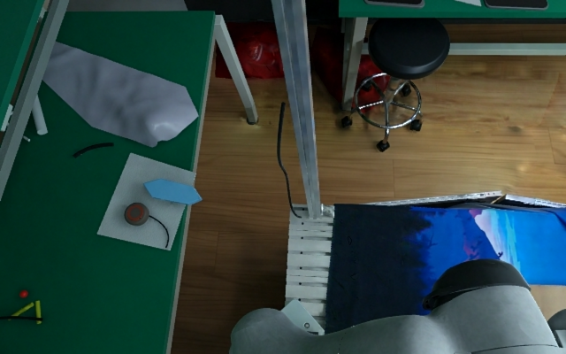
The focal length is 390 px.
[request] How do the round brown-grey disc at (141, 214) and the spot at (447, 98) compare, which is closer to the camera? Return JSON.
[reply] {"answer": "round brown-grey disc at (141, 214)"}
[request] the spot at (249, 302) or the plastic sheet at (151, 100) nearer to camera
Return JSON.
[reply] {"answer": "plastic sheet at (151, 100)"}
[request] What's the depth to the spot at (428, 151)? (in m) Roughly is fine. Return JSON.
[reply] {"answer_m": 1.9}
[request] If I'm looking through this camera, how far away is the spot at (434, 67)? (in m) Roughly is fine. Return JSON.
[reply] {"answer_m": 1.4}
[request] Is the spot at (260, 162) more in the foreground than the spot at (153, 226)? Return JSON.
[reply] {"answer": false}
